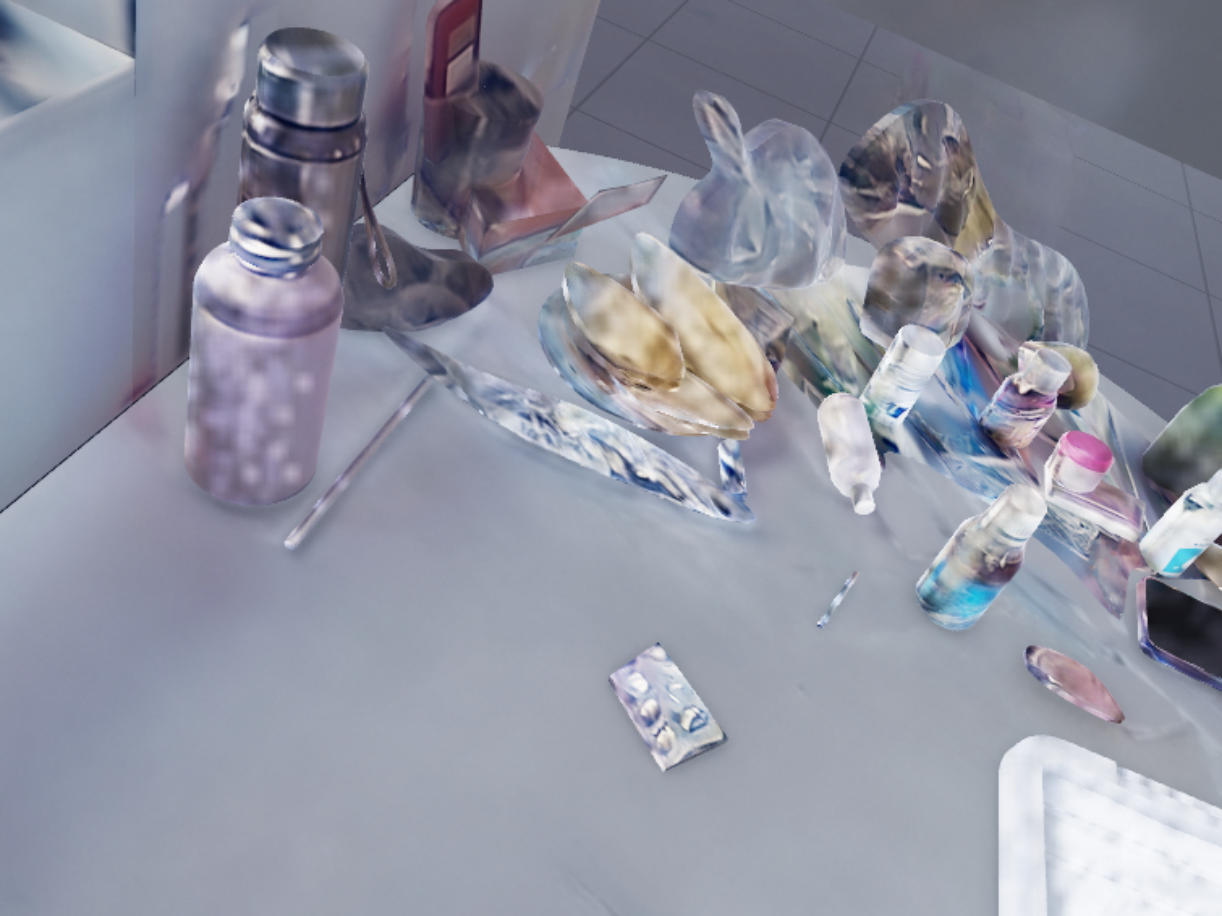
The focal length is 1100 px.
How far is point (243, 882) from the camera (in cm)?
50.0
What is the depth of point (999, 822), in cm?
65.3
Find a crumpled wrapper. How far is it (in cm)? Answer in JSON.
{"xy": [567, 434], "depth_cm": 76.1}
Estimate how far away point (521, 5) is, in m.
1.055
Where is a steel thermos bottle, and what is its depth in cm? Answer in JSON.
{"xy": [305, 115], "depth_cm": 60.0}
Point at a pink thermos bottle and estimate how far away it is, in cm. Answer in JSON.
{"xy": [235, 360], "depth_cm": 57.4}
